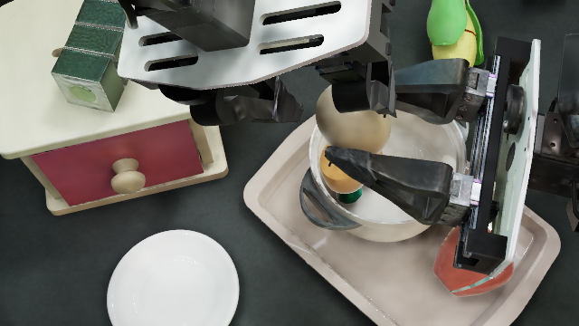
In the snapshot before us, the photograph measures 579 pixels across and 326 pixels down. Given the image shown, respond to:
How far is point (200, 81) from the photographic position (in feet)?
1.16

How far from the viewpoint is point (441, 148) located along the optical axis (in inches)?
22.61

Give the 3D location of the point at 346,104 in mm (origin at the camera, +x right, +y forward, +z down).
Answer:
(28, 356, -29)

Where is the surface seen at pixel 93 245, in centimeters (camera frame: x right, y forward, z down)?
(-15.7, 57.8, 6.6)

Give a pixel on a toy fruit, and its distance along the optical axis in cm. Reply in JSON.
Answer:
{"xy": [481, 289], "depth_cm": 51.5}

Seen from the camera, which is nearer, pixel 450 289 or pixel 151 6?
pixel 151 6

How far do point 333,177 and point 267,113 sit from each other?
0.428ft

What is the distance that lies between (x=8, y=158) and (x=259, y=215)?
190mm

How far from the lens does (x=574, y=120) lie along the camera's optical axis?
35.9cm

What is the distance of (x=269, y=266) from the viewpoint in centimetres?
56.4

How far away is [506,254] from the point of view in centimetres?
40.3

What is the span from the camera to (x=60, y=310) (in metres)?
0.56

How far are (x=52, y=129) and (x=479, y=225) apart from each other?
29.4 centimetres

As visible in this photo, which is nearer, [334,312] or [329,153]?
[329,153]

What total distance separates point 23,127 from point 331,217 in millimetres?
226

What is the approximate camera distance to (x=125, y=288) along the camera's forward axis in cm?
55.3

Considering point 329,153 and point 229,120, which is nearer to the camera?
point 229,120

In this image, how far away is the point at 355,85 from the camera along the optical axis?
1.147 ft
